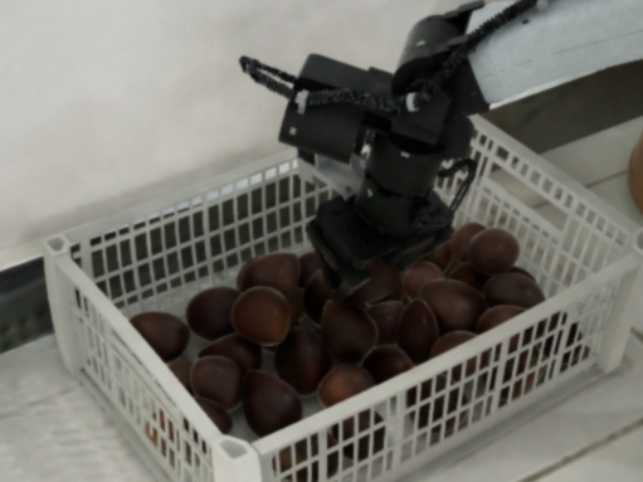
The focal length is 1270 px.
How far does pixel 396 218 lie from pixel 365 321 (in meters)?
0.122

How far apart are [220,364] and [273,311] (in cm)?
6.4

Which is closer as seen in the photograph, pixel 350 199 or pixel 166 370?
pixel 166 370

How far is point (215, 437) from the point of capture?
0.909 metres

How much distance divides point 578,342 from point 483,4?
342 millimetres

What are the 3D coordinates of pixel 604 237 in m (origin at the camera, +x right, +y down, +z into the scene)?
(0.251, -0.003, 1.126)

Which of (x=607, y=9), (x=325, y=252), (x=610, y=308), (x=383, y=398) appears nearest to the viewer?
(x=607, y=9)

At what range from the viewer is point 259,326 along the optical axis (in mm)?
1094

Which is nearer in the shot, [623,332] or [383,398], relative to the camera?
[383,398]

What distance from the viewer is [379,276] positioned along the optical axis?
109.9 centimetres

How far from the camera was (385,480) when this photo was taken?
3.434 ft

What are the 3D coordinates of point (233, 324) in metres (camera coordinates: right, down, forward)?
(-0.077, 0.072, 1.110)

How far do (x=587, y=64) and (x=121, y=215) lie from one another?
443 mm

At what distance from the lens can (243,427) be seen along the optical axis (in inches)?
43.24

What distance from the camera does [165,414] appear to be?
101.1cm

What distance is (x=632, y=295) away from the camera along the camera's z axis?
110.3cm

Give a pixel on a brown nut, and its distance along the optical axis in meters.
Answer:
[482,252], 1.172 meters

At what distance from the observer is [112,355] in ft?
3.503
